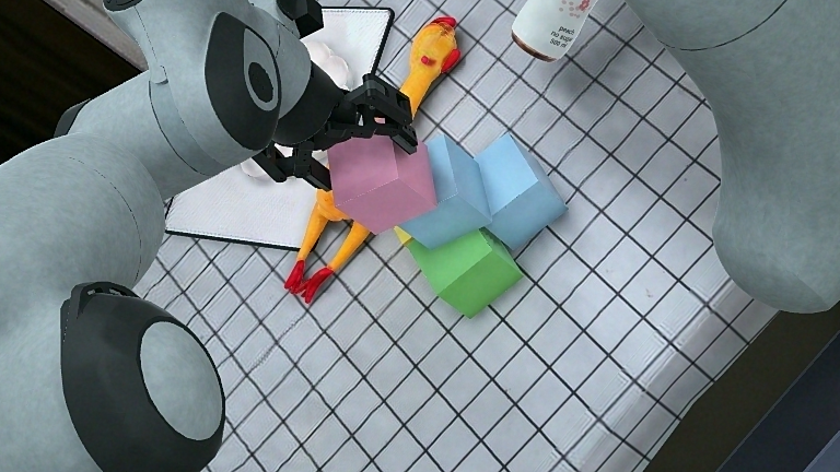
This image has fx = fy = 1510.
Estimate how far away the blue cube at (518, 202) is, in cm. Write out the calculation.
True span ≈ 9.8 cm
Opposite edges: (480, 153), (539, 230)
Apparent span = √((539 - 480)² + (230 - 153)²) = 97 px
Distance from the camera = focal length × true span / apparent span = 1510 × 9.8 / 97 = 152.6 cm
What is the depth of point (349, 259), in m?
1.62
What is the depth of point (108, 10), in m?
1.14
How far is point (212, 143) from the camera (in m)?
1.12
